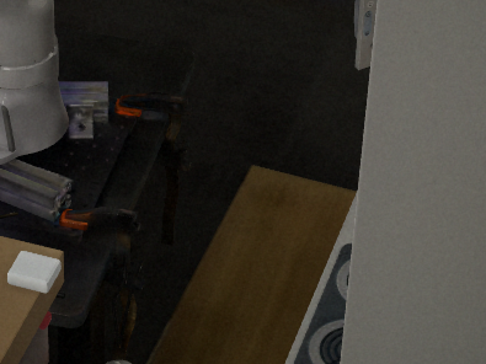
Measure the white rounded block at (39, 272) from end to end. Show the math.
Actual size ~ 4.6 cm
Endpoints: (12, 266), (56, 277)
Size in pixels = sqrt((56 - 12)**2 + (277 - 266)**2) = 45 px
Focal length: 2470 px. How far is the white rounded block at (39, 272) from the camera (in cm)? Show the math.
Distance from the camera = focal length * actual size / size in pixels = 2470 * 4.6 / 45 = 252.5 cm
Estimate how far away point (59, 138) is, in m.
3.421
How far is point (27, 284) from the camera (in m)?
2.465
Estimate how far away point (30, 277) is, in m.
2.463
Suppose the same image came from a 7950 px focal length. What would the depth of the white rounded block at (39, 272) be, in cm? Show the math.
Distance from the camera = focal length * actual size / size in pixels = 7950 * 4.6 / 45 = 812.7 cm
